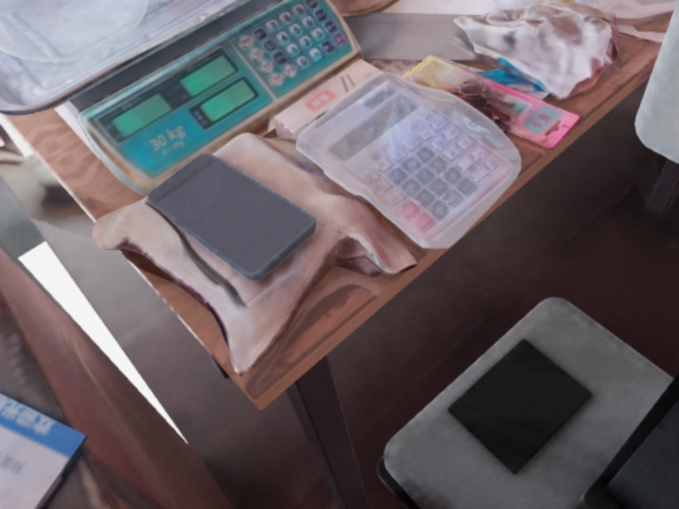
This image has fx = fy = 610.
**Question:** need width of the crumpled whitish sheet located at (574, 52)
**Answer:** Just about 13.8 cm.

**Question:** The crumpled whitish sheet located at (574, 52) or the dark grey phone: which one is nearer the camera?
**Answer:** the dark grey phone

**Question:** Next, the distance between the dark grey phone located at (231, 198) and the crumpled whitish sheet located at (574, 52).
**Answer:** approx 39.5 cm

